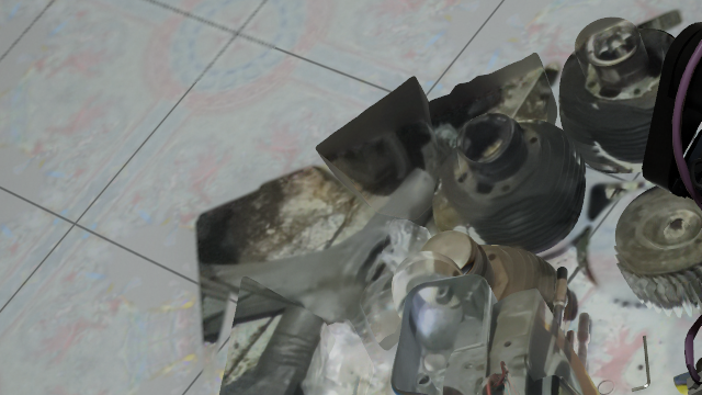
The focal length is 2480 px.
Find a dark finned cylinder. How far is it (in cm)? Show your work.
Pixel: (534, 181)
Edges: (440, 170), (584, 195)
Size in pixels = sqrt((584 - 440)**2 + (195 - 170)**2) = 146 px
Physical size ~ 14.9 cm
Depth = focal length * physical size / size in pixels = 2480 * 14.9 / 146 = 253.1 cm
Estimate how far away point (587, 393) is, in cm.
212.4
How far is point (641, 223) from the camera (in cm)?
233.8
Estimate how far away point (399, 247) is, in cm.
250.1
